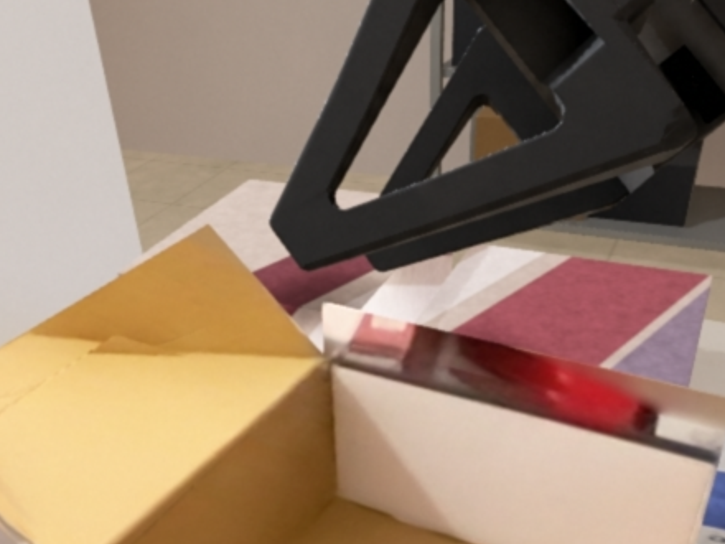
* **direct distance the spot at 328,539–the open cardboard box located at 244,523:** 85 mm
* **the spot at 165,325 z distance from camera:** 486 mm
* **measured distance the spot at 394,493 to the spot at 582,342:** 188 mm
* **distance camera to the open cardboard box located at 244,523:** 489 mm
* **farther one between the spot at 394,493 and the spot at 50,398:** The spot at 394,493
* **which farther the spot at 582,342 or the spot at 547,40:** The spot at 582,342
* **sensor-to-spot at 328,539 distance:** 550 mm
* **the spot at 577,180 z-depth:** 148 mm
